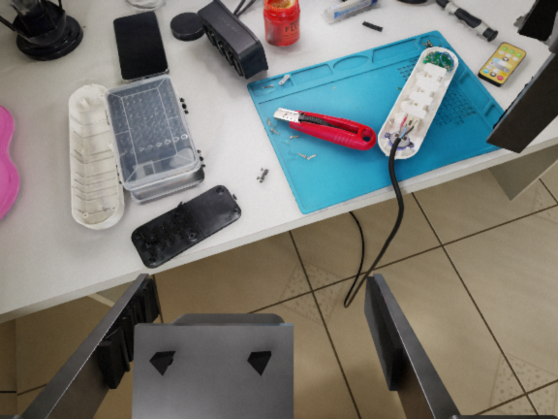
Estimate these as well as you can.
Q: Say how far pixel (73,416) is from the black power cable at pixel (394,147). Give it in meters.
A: 0.431
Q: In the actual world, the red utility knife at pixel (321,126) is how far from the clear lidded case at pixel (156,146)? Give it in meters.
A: 0.210
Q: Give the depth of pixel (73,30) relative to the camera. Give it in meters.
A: 0.608
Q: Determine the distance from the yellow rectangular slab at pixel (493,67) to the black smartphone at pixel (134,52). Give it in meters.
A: 0.550
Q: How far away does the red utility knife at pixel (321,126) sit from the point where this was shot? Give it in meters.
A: 0.491
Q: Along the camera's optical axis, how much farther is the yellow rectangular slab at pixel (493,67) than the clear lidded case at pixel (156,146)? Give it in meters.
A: 0.103
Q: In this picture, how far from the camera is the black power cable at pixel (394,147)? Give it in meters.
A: 0.463
